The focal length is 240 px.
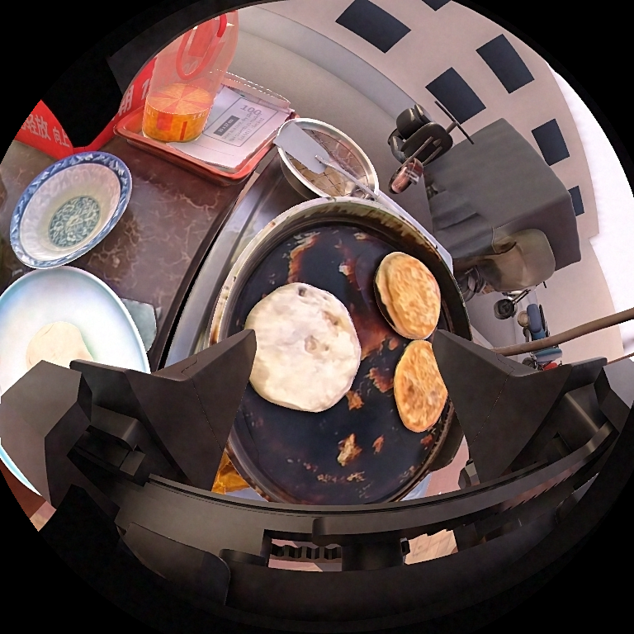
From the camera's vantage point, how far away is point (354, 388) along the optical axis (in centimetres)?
35.3

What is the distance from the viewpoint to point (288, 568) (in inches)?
30.49

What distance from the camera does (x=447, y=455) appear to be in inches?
15.82

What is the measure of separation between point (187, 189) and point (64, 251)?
0.648ft

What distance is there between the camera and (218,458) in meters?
0.07

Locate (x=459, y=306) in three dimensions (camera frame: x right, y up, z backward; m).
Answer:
(0.331, 0.024, -0.497)

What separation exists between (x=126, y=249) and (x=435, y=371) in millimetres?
559

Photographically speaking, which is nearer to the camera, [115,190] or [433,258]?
[115,190]

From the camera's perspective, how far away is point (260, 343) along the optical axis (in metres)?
0.28

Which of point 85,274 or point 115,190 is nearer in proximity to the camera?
point 85,274

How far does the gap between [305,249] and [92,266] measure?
0.984ft

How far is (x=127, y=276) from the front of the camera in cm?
22.7

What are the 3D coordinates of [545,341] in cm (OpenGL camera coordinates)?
(167.4, -17.9, -121.3)

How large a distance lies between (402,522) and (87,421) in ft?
0.19

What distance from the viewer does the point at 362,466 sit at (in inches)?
13.17

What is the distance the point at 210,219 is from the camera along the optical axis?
0.991 feet

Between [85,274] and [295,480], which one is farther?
[295,480]
